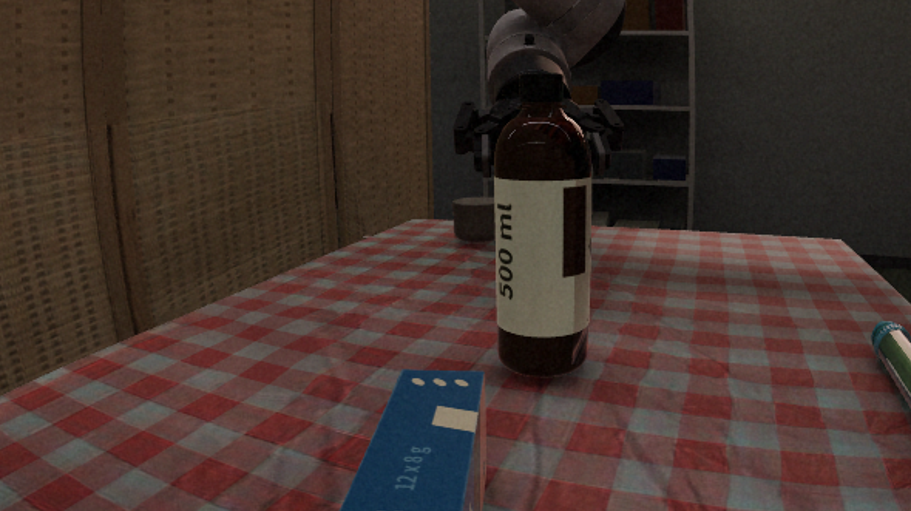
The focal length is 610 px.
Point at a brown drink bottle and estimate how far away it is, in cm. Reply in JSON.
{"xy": [533, 307], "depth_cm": 38.8}
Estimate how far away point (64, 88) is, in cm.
58.1
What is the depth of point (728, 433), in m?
0.321
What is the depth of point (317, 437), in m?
0.337
